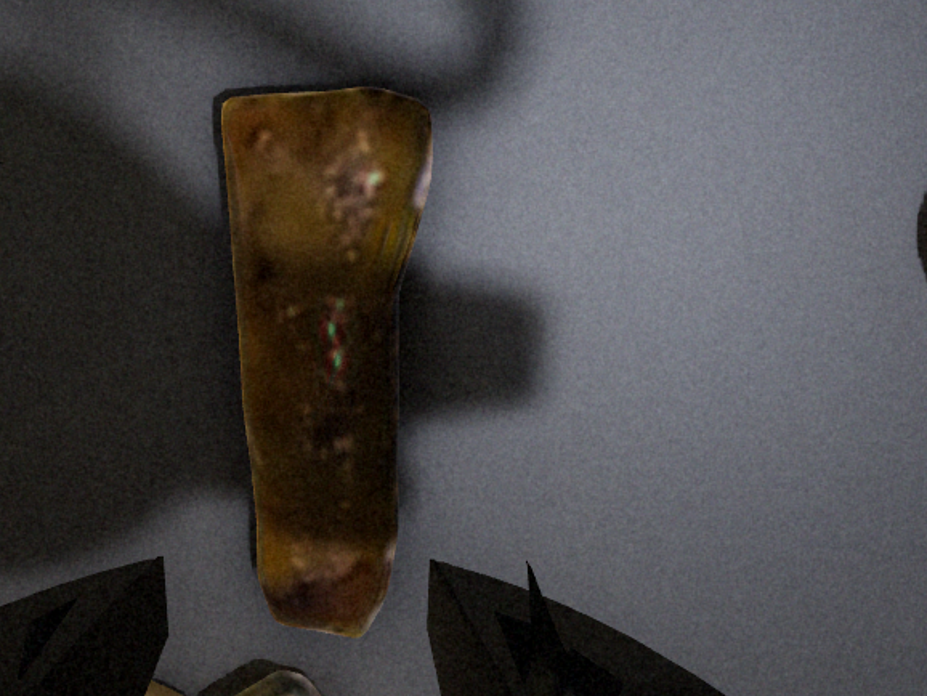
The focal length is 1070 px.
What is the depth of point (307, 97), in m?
0.142
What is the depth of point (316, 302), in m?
0.147
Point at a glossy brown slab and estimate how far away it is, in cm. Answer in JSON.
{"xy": [315, 153], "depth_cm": 14.2}
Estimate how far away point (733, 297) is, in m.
0.160
